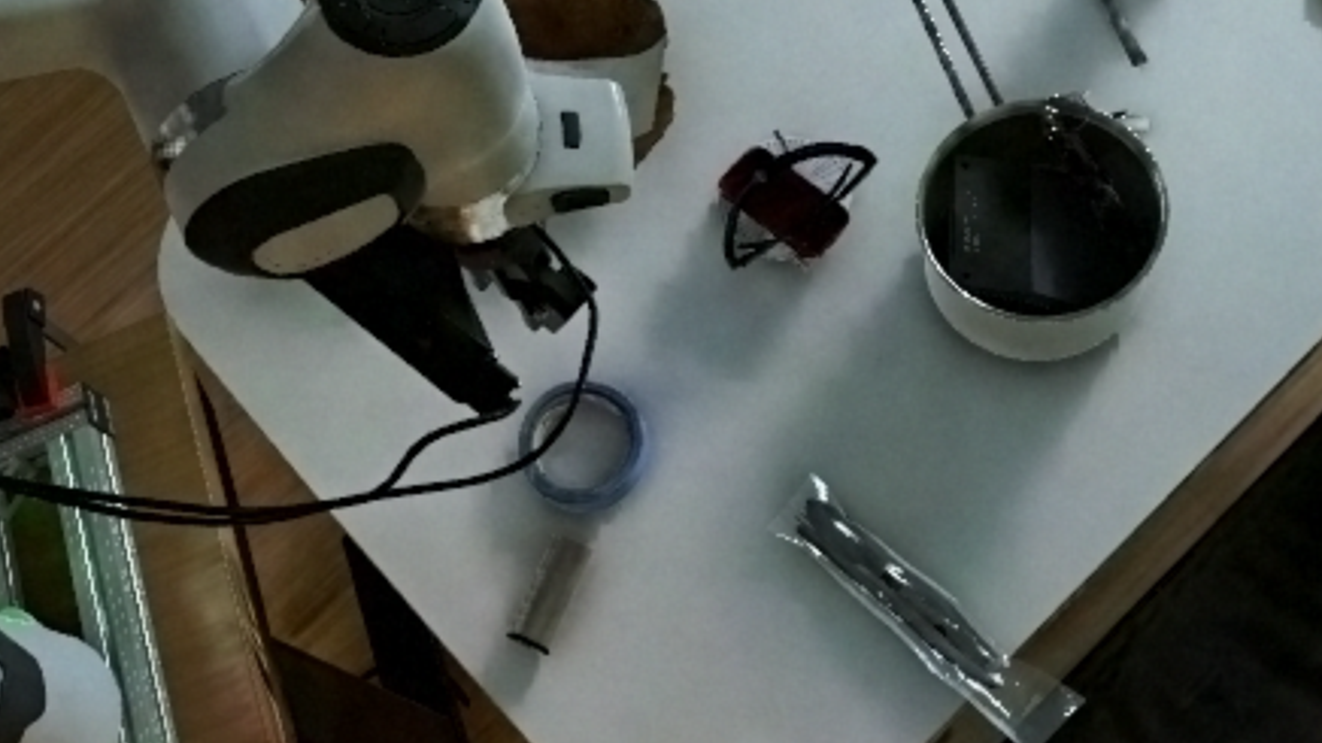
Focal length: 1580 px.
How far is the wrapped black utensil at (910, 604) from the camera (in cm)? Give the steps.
Physical size ≈ 23.6 cm
Edges: (787, 503), (1058, 727)
Size in pixels = sqrt((1058 - 787)^2 + (727 - 503)^2) = 352 px
Depth = focal length * physical size / size in pixels = 1580 * 23.6 / 352 = 105.9 cm
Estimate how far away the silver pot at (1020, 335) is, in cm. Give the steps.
Physical size ≈ 14.8 cm
Edges: (928, 160), (1145, 147)
Size in pixels = sqrt((1145 - 928)^2 + (160 - 147)^2) = 217 px
Depth = focal length * physical size / size in pixels = 1580 * 14.8 / 217 = 107.8 cm
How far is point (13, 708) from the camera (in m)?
1.028
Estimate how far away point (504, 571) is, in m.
1.191
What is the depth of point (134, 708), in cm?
115.0
